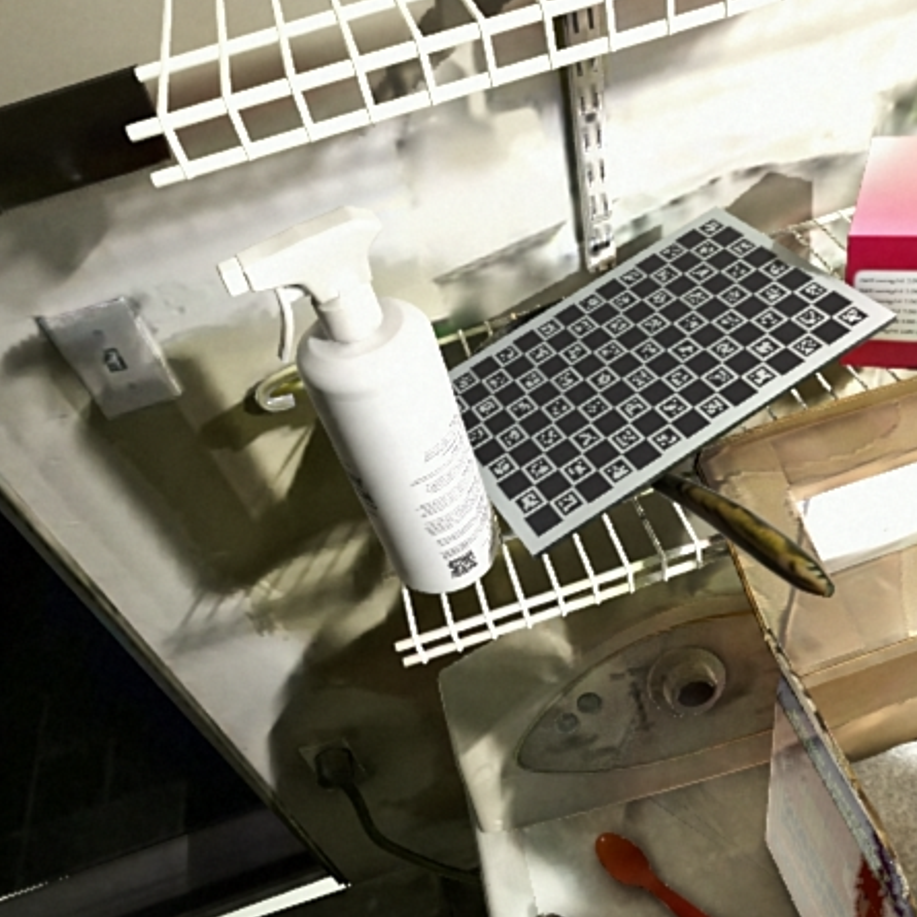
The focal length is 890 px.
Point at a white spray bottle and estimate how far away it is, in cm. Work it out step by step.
Location: (427, 470)
Opposite edges: (346, 470), (463, 425)
Size in pixels = √((463 − 346)² + (470 − 425)²) = 125 px
True size ≈ 7.6 cm
Distance = focal length × true size / size in pixels = 890 × 7.6 / 125 = 54.1 cm
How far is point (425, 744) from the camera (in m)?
1.327
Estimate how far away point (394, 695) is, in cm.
121.9
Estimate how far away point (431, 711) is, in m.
1.271
